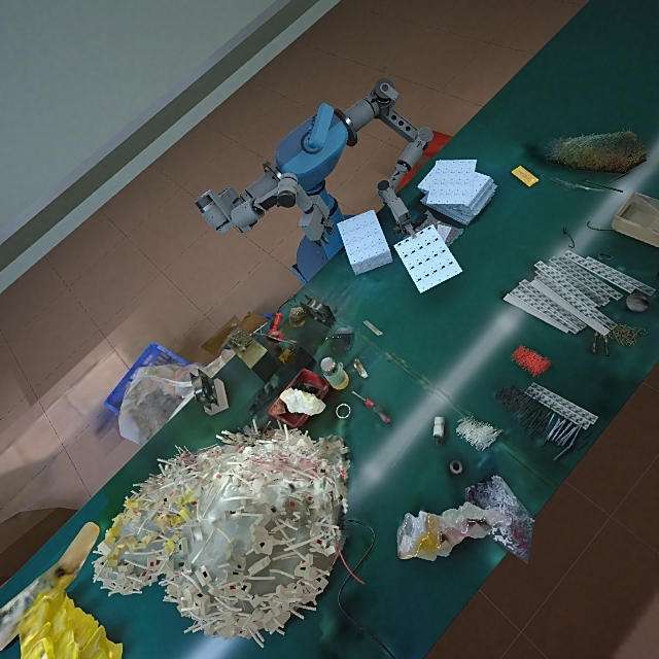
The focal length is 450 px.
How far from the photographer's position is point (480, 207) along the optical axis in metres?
1.832

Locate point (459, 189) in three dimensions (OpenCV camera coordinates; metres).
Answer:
(0.532, -0.570, 1.846)

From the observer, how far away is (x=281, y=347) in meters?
1.811

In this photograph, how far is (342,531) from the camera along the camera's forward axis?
1443mm

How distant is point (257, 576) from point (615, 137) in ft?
6.708

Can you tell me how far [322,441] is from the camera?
5.173 ft

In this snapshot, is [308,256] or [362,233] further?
[308,256]

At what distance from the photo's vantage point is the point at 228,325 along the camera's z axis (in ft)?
8.276

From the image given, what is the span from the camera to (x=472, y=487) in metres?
1.409

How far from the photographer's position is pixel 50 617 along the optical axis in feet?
4.922

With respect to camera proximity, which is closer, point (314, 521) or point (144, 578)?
point (314, 521)

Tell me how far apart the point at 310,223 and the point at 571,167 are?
45.31 inches

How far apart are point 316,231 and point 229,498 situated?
36.41 inches

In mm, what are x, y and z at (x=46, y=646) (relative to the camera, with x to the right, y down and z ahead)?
(-867, 972, 1386)

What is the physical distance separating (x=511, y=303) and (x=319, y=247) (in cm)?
129.7

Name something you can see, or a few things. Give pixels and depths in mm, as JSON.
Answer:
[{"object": "white populated circuit board", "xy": [431, 258], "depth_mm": 1686}]

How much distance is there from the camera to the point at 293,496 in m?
1.383
